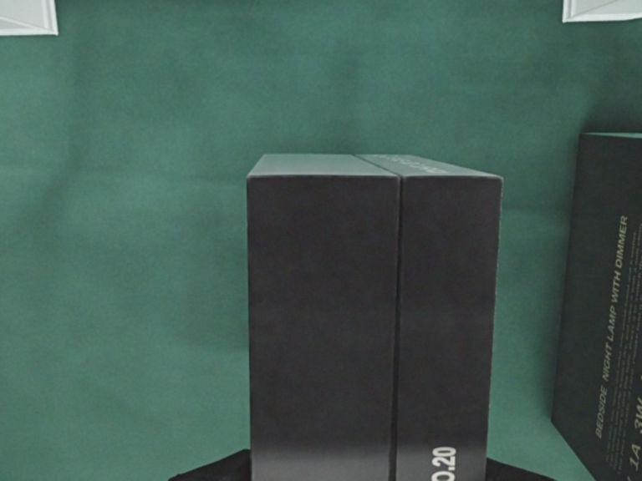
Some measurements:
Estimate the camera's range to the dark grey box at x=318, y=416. 12.3 centimetres.
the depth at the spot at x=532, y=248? 27.0 centimetres.
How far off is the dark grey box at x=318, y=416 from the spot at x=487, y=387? 3.7 centimetres.
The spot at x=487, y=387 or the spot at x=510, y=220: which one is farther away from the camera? The spot at x=510, y=220.
